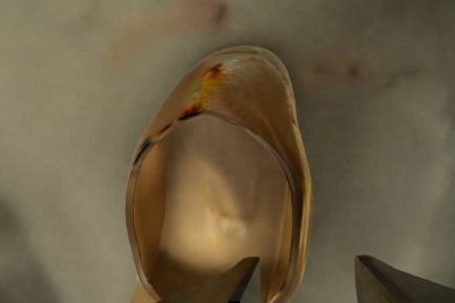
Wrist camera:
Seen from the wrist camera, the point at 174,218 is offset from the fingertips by 7.2 centimeters to the left.
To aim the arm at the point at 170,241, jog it 7.5 centimeters to the left and 0.2 centimeters up.
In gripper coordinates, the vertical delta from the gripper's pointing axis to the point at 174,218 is 1.6 centimeters up.
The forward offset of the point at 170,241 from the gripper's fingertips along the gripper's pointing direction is 9.7 centimeters.
